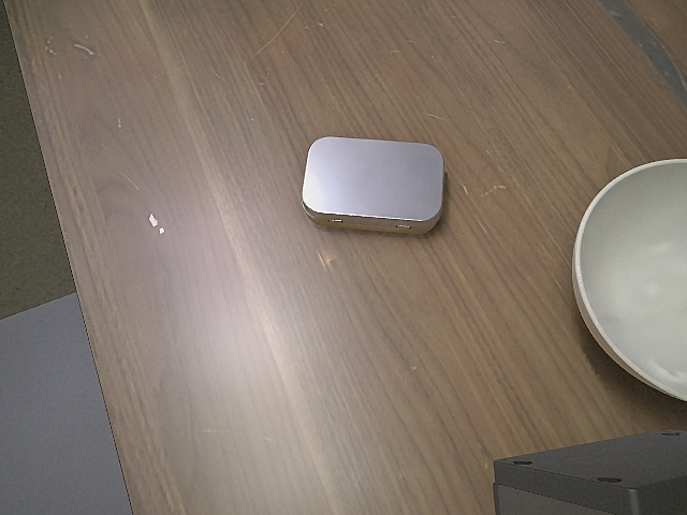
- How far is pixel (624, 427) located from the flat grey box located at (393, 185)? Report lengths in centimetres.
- About 20.6cm.
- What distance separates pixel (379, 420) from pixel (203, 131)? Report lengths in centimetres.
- They're about 24.7cm apart.
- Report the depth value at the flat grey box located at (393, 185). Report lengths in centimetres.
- About 34.5cm from the camera.
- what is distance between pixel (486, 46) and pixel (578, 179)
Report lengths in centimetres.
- roughly 13.2cm
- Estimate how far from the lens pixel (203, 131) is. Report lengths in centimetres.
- It's 39.2cm away.
